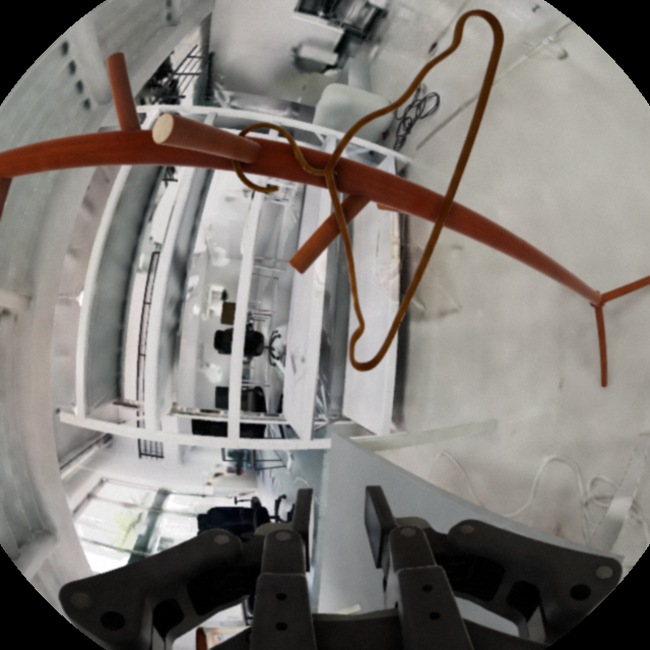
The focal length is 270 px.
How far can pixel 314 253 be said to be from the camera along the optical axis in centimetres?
23.3

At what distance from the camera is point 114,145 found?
13.7 cm

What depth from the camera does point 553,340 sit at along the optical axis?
746 millimetres

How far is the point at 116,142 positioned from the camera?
0.137 meters

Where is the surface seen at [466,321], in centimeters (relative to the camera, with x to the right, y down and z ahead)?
(69.4, -1.7, 120.1)

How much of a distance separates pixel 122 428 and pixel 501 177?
2.220m

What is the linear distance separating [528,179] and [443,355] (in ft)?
3.240

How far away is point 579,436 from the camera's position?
0.571 meters

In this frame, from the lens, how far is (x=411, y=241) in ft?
5.572

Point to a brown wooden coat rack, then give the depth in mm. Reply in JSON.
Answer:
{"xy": [141, 145], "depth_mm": 146}

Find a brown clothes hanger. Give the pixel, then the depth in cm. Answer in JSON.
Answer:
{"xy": [452, 188], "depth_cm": 19.8}

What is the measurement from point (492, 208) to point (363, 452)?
121.2cm

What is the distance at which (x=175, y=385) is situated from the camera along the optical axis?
161.4 cm

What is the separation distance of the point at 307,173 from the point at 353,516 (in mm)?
705

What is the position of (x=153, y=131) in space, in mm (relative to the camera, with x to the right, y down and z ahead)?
(-90, -102, 96)

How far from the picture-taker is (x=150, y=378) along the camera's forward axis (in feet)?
3.575

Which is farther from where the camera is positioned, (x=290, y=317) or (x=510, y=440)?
(x=290, y=317)

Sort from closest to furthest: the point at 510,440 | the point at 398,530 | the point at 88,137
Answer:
the point at 398,530 → the point at 88,137 → the point at 510,440

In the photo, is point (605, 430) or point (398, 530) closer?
point (398, 530)

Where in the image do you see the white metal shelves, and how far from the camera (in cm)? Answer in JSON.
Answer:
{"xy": [115, 226], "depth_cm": 117.5}
